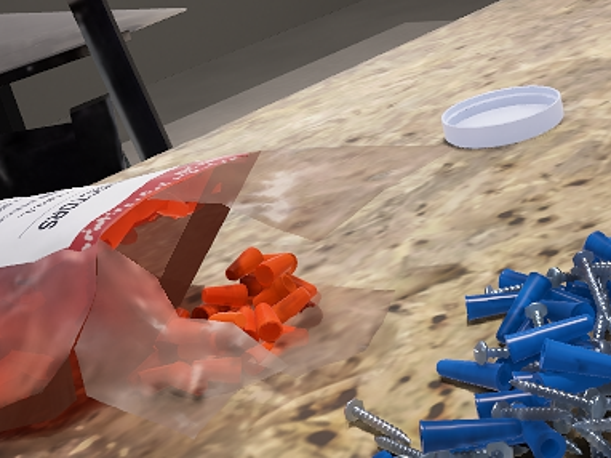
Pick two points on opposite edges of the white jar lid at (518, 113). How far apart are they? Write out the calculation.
True span ≈ 6.7 cm
Opposite edges: (443, 129), (562, 105)
Span in pixels = sqrt((562 - 443)^2 + (129 - 105)^2) = 121 px
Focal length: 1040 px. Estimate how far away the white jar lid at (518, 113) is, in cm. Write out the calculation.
Distance from the camera = focal length * true span / span in pixels = 1040 * 6.7 / 121 = 57.6 cm
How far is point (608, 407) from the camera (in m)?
0.293
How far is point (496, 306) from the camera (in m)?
0.378
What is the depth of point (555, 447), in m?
0.282
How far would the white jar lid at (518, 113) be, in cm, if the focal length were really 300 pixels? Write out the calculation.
Distance from the camera = focal length * true span / span in pixels = 300 * 6.7 / 121 = 16.6 cm
